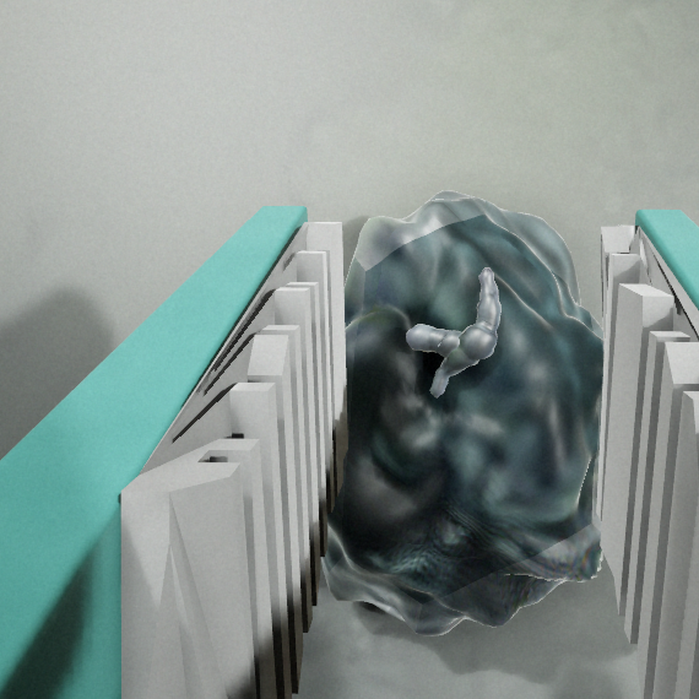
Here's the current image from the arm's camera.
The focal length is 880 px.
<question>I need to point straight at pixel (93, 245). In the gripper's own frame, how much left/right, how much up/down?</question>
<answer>left: 74 millimetres, down: 21 millimetres</answer>
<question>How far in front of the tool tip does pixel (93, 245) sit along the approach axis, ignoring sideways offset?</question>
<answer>approximately 90 millimetres</answer>
